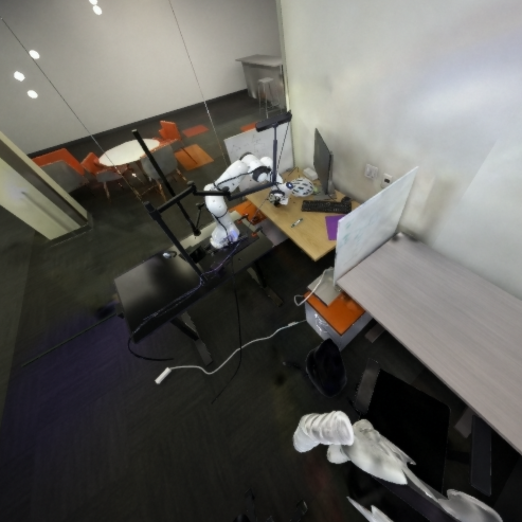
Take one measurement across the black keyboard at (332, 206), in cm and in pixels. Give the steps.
Real span ≈ 44.4 cm
Edge pixels: (301, 205), (351, 208)
Apparent span = √((351 − 301)² + (208 − 205)²) = 50 px
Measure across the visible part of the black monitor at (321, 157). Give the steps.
Real span ≈ 58.1 cm
Edge pixels: (319, 132), (325, 199)
Apparent span = √((325 − 319)² + (199 − 132)²) = 67 px
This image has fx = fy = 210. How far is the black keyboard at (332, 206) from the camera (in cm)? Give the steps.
Depth = focal length × real span ÷ apparent span = 210 × 44.4 ÷ 50 = 186.5 cm
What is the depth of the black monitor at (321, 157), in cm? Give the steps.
Depth = focal length × real span ÷ apparent span = 210 × 58.1 ÷ 67 = 182.1 cm
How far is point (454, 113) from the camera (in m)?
1.122
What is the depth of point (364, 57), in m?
1.346
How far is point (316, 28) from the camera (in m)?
1.513
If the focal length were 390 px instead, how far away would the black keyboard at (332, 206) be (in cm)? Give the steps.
Depth = focal length × real span ÷ apparent span = 390 × 44.4 ÷ 50 = 346.3 cm
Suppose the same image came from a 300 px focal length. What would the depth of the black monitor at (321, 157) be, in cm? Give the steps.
Depth = focal length × real span ÷ apparent span = 300 × 58.1 ÷ 67 = 260.1 cm
